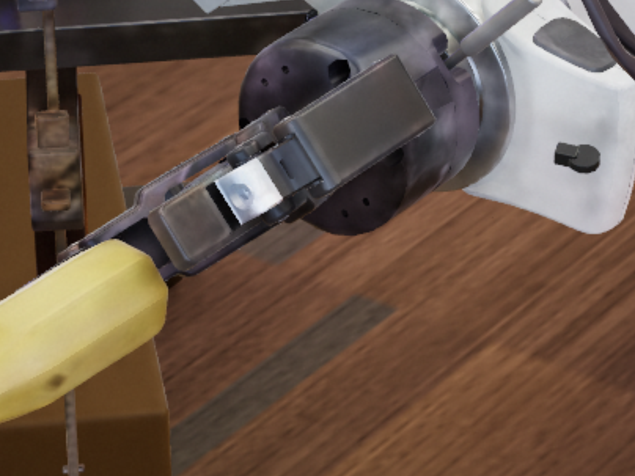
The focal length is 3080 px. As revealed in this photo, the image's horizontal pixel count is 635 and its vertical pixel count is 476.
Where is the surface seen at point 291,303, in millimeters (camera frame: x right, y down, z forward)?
(-22, 55, 2591)

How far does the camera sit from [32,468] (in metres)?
1.90

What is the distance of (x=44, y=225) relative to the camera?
129.1 cm

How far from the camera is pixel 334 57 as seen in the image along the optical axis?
41.57 inches

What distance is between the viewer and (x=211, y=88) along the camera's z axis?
2.94 metres

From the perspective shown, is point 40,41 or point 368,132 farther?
point 40,41

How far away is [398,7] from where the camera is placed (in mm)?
1084

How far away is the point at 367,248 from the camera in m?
2.67

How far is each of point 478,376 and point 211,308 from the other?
244mm

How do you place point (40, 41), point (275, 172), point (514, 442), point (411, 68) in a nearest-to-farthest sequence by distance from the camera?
point (275, 172)
point (411, 68)
point (40, 41)
point (514, 442)

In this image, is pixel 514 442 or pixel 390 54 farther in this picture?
pixel 514 442

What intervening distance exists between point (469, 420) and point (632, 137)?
1.37 m

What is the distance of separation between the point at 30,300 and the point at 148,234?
10.6 cm

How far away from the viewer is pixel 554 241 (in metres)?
2.68

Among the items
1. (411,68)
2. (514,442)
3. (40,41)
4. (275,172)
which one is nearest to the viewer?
(275,172)

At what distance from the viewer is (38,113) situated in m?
1.27

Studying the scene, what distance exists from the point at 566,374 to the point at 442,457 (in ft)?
0.52

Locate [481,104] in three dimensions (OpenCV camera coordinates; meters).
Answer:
(0.058, -0.048, 1.097)

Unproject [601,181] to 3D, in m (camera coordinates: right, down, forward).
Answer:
(0.099, -0.020, 1.081)

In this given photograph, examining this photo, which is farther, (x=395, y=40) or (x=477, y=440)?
(x=477, y=440)

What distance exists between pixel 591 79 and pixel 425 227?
1641 mm

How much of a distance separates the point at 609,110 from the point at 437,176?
6.5 centimetres

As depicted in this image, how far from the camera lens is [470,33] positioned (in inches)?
42.03
